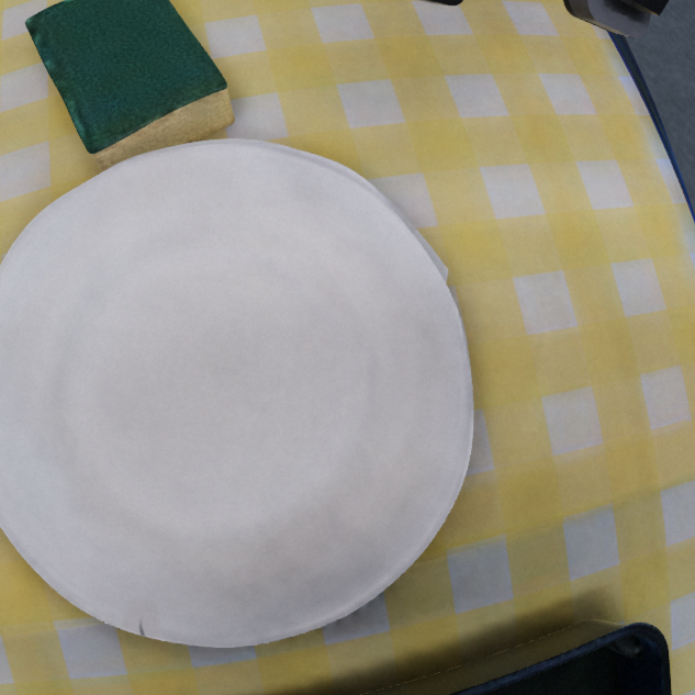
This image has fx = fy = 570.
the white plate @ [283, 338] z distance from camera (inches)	8.8
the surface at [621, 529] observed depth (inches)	9.2
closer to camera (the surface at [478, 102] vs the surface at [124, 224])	surface at [124, 224]
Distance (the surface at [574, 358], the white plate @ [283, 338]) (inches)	5.1
